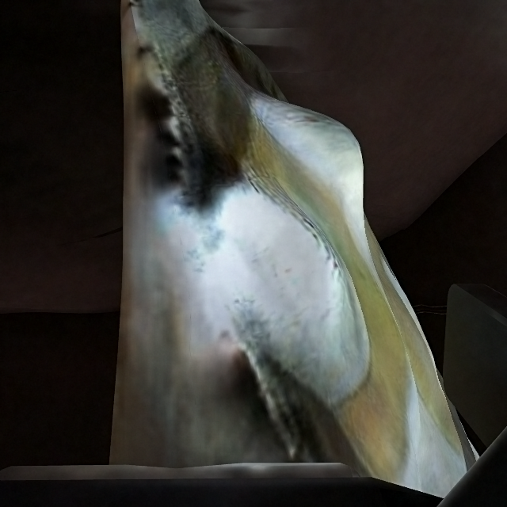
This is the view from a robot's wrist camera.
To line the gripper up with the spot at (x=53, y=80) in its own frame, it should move 6.1 cm left and 5.6 cm up.
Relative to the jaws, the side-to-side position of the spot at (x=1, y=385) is 15.4 cm left.
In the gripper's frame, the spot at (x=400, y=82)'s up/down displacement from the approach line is 6.4 cm up.
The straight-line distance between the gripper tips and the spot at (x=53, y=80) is 11.5 cm.
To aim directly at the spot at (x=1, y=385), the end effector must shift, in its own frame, down.
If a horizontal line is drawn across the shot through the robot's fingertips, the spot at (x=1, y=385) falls below it.
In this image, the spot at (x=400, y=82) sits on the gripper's right.
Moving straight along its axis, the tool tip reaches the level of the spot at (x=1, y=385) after 21.6 cm.
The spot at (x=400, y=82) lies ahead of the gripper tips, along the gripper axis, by 16.1 cm.
